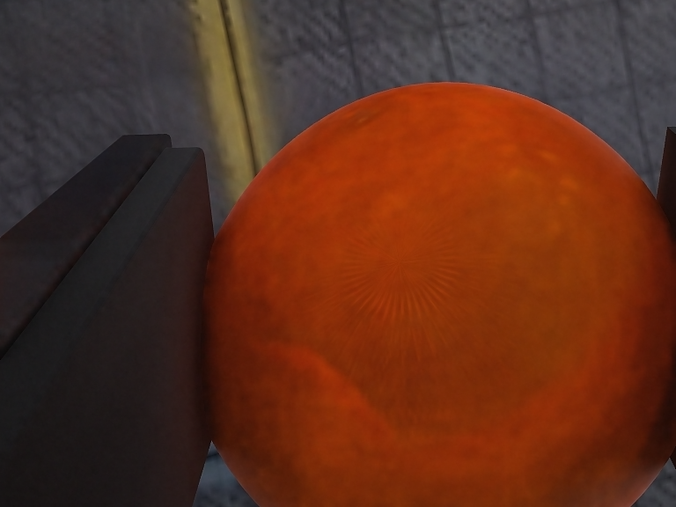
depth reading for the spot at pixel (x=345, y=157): 62 millimetres
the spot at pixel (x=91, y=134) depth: 144 millimetres
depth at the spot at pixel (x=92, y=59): 146 millimetres
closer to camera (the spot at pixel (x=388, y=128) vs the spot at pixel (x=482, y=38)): the spot at pixel (x=388, y=128)
